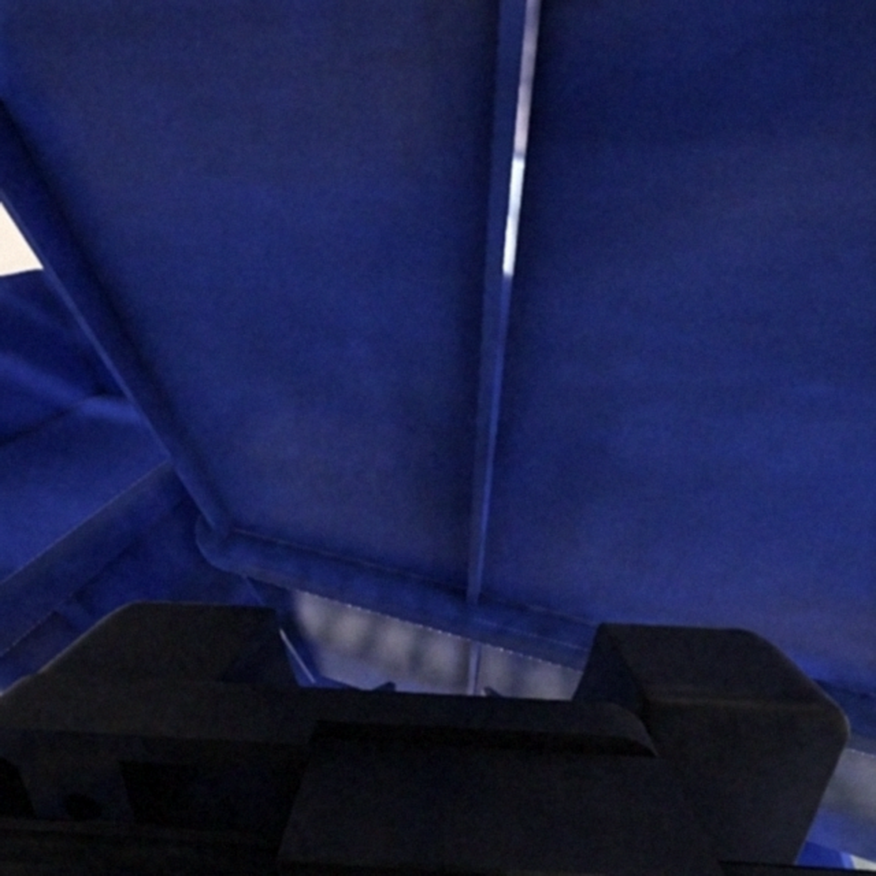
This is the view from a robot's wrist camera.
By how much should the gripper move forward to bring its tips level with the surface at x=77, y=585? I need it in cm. 0.8 centimeters.
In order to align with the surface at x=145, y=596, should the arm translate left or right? Left.
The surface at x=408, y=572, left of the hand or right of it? Left.
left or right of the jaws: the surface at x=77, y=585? Left.
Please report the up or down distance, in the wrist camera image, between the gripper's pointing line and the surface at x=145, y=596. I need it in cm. Up: 0.4 centimeters.
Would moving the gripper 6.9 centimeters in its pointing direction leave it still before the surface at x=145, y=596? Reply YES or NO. NO.
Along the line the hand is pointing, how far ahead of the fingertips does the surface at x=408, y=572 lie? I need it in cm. 2.2 centimeters.
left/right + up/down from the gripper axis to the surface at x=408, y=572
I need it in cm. Left: 1.2 centimeters, then up: 3.5 centimeters.
